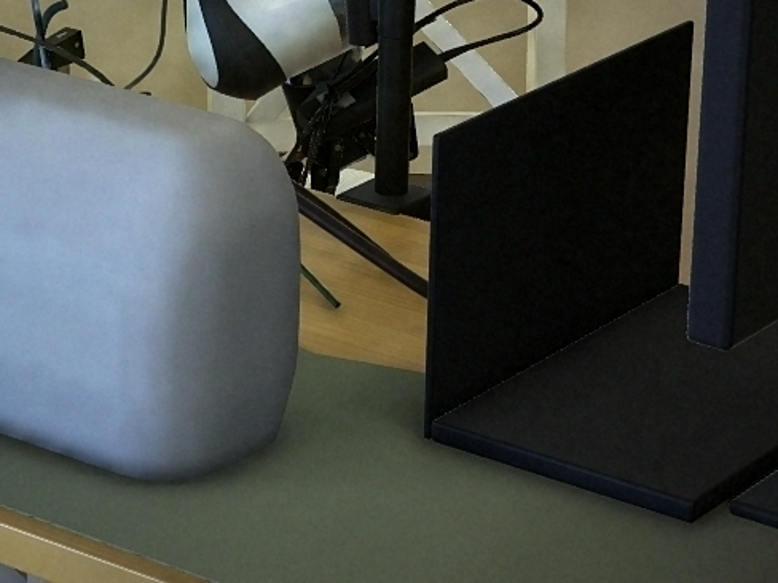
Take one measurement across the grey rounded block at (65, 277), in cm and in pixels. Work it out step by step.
Real size ≈ 24.3 cm
Endpoints: (25, 441), (114, 86)
Size in pixels = √((114 - 25)² + (441 - 86)²) = 366 px
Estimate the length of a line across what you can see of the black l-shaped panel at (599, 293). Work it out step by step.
Real size ≈ 30.0 cm
Endpoints: (483, 113), (731, 497)
Size in pixels = √((731 - 483)² + (497 - 113)²) = 457 px
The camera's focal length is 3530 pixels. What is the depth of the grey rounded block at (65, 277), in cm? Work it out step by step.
Distance = focal length × real size / size in pixels = 3530 × 24.3 / 366 = 234.4 cm
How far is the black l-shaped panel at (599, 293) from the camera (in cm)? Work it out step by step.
Distance = focal length × real size / size in pixels = 3530 × 30.0 / 457 = 231.7 cm
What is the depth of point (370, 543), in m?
2.22
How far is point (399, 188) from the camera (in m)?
2.79
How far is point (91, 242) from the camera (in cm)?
226.2
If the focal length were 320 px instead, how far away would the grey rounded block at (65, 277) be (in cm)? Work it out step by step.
Distance = focal length × real size / size in pixels = 320 × 24.3 / 366 = 21.2 cm
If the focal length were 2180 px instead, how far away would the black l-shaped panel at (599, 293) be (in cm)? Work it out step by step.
Distance = focal length × real size / size in pixels = 2180 × 30.0 / 457 = 143.1 cm
